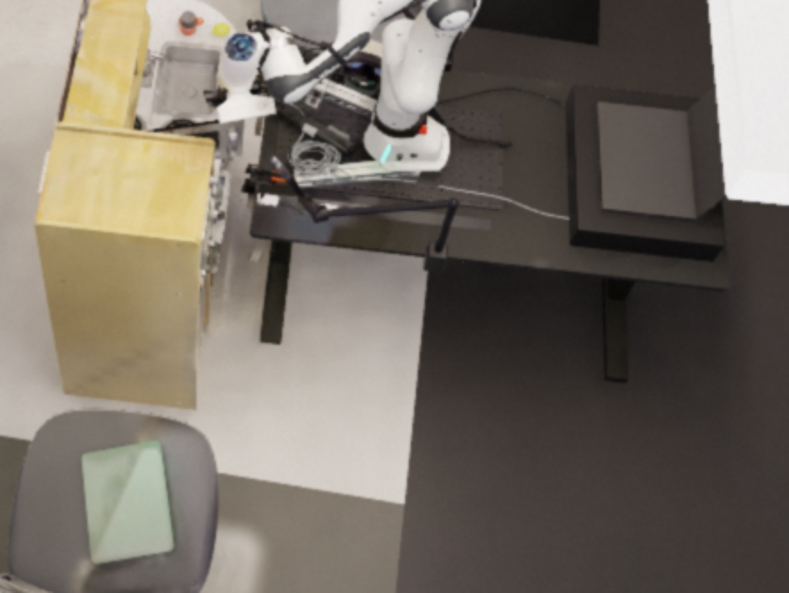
[INFO] the pale green rectangular slab located at (132, 508) width (real): 19 cm
